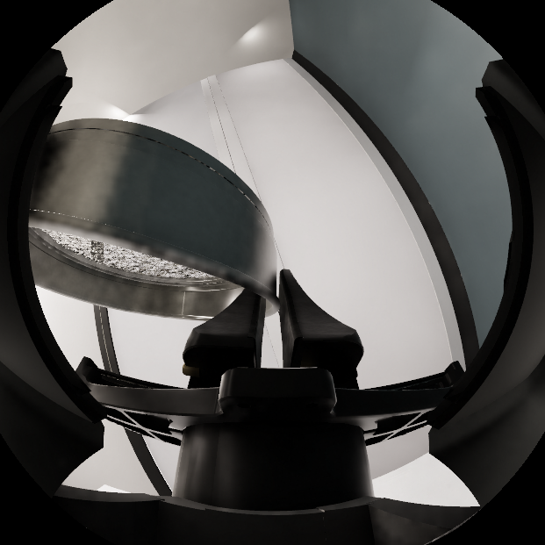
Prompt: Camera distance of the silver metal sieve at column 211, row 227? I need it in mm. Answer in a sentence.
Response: The camera is 61 mm from the silver metal sieve at column 211, row 227.

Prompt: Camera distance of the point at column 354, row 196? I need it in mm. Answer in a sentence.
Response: The camera is 844 mm from the point at column 354, row 196.

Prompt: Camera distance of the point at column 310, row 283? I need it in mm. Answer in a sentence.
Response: The camera is 788 mm from the point at column 310, row 283.

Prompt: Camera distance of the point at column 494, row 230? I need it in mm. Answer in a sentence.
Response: The camera is 420 mm from the point at column 494, row 230.

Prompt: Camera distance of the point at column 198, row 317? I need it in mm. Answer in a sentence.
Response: The camera is 205 mm from the point at column 198, row 317.

